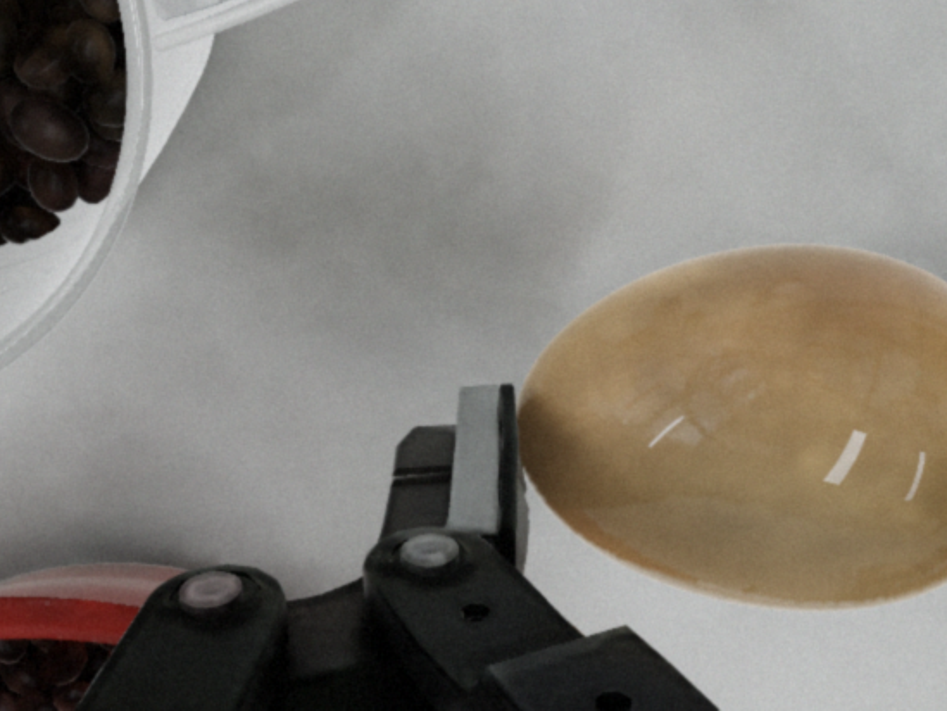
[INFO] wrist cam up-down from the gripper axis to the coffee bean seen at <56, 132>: Up by 3.6 cm.
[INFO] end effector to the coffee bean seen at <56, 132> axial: 1.4 cm.
